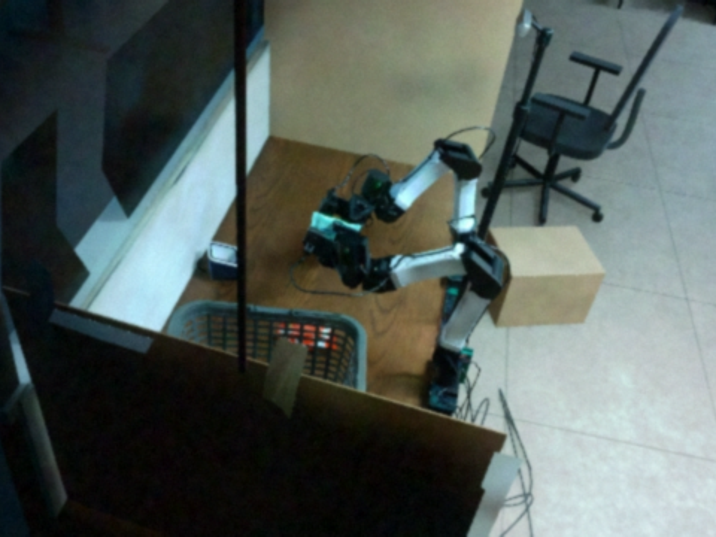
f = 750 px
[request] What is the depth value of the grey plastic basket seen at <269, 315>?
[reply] roughly 1.74 m
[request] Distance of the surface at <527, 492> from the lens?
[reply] roughly 2.64 m
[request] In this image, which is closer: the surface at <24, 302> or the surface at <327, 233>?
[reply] the surface at <24, 302>
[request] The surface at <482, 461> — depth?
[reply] roughly 1.13 m
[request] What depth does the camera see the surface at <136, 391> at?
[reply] roughly 1.29 m
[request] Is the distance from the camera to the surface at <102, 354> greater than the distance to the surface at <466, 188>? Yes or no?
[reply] no
